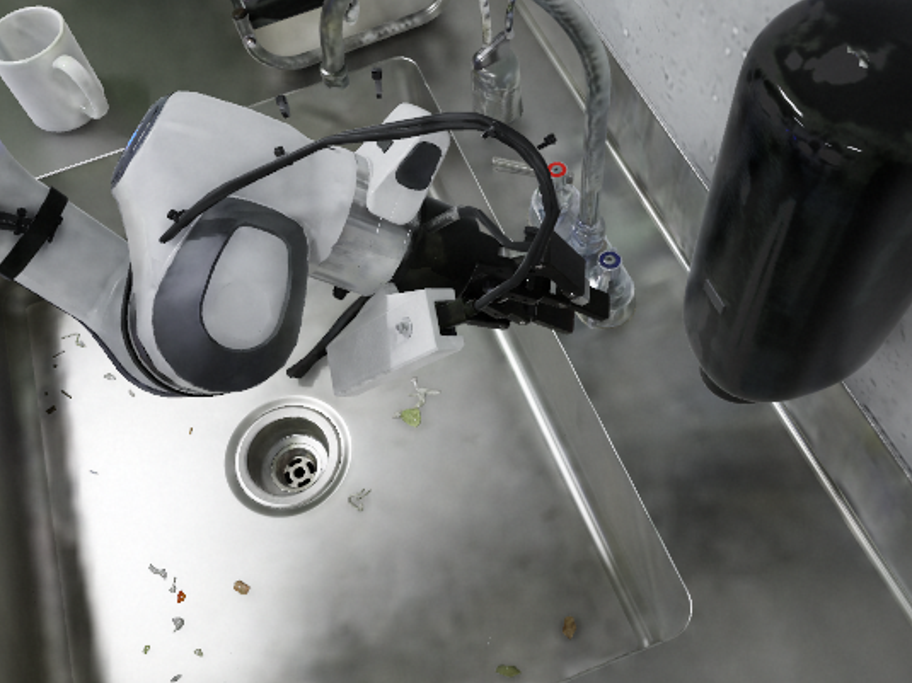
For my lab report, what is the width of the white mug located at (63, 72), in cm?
8.1

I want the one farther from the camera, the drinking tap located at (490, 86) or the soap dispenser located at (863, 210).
drinking tap

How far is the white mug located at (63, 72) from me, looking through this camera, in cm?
88.9

